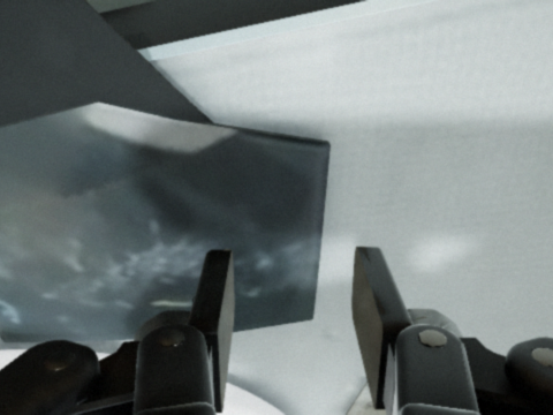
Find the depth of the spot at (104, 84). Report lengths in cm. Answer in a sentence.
The spot at (104, 84) lies at roughly 11.9 cm from the camera.
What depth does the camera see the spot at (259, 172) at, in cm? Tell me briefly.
The depth of the spot at (259, 172) is 13.7 cm.
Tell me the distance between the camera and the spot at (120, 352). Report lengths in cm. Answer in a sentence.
The estimated depth of the spot at (120, 352) from the camera is 10.1 cm.
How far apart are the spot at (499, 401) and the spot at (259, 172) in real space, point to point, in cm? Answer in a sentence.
The Euclidean distance from the spot at (499, 401) to the spot at (259, 172) measures 7.7 cm.
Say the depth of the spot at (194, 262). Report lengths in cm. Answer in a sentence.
The distance between the lens and the spot at (194, 262) is 15.5 cm.
